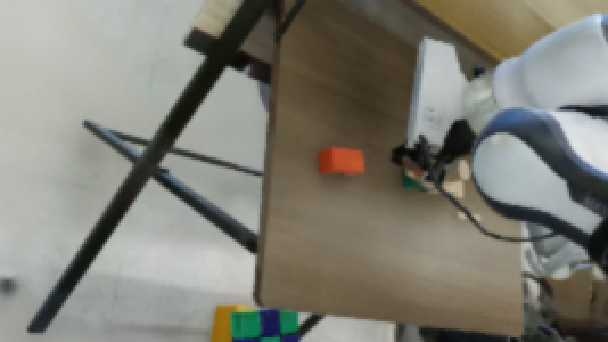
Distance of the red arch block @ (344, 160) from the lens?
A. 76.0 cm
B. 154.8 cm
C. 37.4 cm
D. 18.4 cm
A.

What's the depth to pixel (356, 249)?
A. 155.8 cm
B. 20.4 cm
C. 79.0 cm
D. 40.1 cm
C.

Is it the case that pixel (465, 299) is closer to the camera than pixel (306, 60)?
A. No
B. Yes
A.

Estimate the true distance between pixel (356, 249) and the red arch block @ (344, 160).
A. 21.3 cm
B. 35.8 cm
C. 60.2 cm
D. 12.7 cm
D.

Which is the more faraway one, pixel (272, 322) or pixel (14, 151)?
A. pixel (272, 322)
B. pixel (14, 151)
A.

